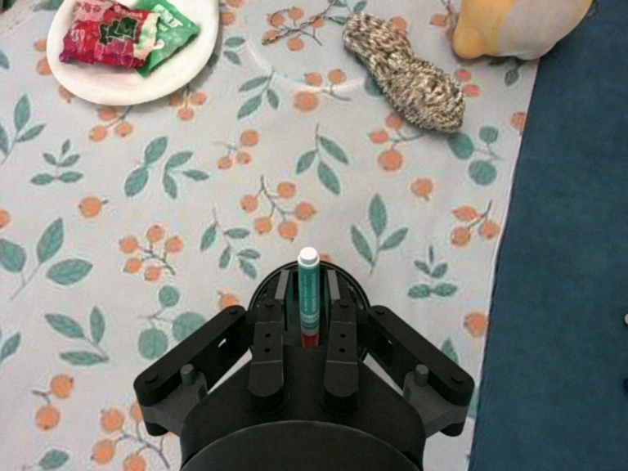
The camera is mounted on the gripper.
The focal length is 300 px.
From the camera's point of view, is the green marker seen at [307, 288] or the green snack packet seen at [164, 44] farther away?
green snack packet
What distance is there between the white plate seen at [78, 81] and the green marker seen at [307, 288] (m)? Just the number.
0.380
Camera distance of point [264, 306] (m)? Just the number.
0.161
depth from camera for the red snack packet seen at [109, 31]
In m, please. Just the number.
0.360
